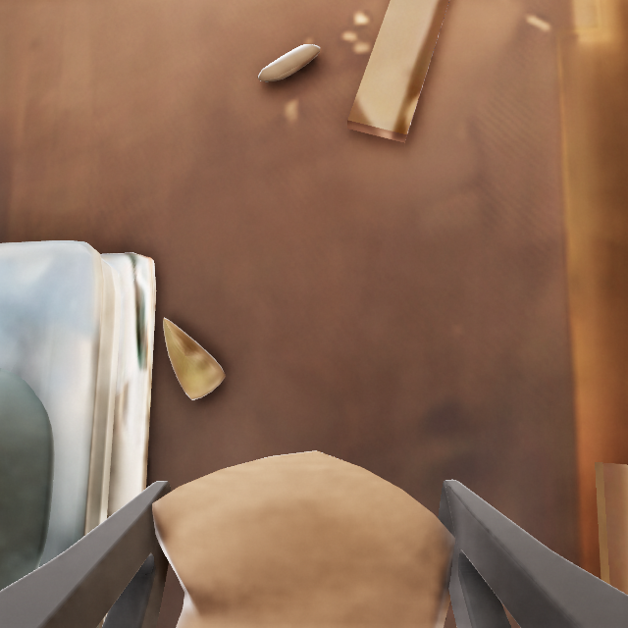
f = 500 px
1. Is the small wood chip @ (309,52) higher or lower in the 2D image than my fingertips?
The small wood chip @ (309,52) is higher in the 2D image.
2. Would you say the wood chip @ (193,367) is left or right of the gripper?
I'm going with left.
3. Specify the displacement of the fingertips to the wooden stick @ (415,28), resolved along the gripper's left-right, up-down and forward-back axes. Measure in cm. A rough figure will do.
Estimate: 5 cm right, 12 cm up and 18 cm forward.
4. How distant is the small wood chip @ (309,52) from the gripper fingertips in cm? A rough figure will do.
20 cm from the fingertips.
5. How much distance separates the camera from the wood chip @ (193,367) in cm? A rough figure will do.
That's 20 cm.
